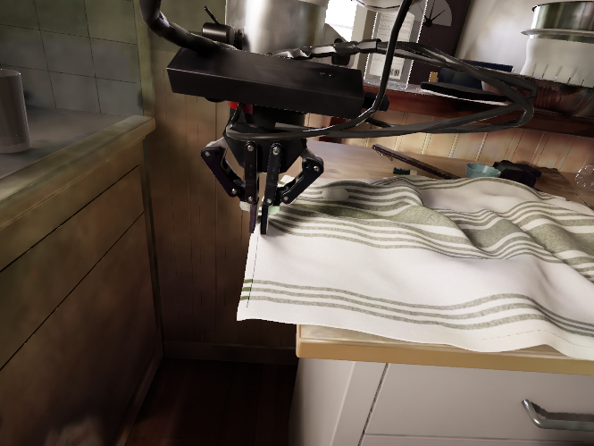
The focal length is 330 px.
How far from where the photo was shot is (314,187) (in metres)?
0.524

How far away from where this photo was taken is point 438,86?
0.681 m

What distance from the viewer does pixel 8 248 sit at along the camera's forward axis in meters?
0.516

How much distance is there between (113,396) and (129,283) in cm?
29.8

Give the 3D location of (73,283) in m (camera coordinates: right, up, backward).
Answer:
(-0.440, -0.119, -0.686)

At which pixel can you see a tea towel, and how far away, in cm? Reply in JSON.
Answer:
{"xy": [491, 246], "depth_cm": 44.4}

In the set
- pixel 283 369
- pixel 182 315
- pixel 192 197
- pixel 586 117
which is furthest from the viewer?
pixel 283 369

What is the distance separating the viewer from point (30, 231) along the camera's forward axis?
55.6cm

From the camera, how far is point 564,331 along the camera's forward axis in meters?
0.297

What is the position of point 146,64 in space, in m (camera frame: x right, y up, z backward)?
(-0.365, 0.387, -0.815)

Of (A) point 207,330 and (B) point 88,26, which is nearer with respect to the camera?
(B) point 88,26

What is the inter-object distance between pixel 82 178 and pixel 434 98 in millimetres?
738

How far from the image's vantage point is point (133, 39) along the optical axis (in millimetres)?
790

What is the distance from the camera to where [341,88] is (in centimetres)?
22.6

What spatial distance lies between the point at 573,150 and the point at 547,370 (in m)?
0.903

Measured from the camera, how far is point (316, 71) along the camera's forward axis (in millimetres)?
235

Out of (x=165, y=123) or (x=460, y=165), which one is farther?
(x=165, y=123)

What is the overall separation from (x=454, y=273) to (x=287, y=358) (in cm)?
110.6
